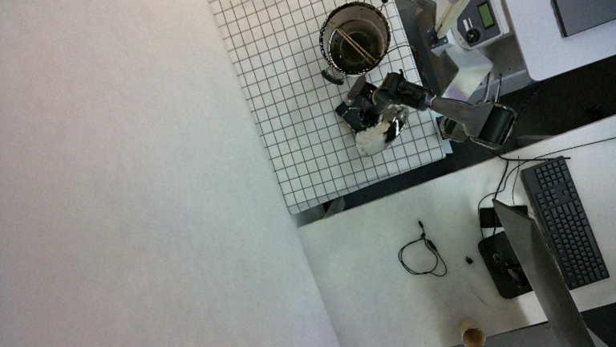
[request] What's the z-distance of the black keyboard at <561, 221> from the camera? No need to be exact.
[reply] approximately 1.3 metres
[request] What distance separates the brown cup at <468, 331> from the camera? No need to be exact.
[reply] approximately 1.4 metres
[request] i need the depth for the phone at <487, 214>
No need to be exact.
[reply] approximately 1.3 metres
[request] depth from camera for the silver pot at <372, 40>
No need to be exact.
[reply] approximately 1.3 metres
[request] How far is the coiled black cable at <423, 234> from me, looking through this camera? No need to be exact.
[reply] approximately 1.4 metres
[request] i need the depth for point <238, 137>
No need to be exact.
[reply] approximately 1.2 metres
